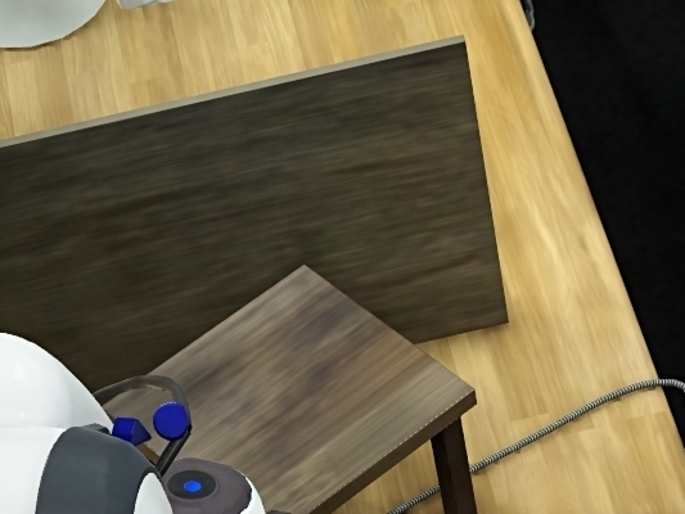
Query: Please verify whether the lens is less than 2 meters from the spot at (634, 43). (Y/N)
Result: N.
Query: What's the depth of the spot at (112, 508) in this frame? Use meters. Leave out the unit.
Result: 1.19
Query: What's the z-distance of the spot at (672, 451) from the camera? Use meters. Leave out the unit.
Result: 2.19
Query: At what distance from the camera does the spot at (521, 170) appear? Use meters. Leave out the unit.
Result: 2.44
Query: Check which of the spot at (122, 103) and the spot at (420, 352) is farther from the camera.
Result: spot at (122, 103)
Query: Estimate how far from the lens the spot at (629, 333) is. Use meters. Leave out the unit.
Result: 2.28
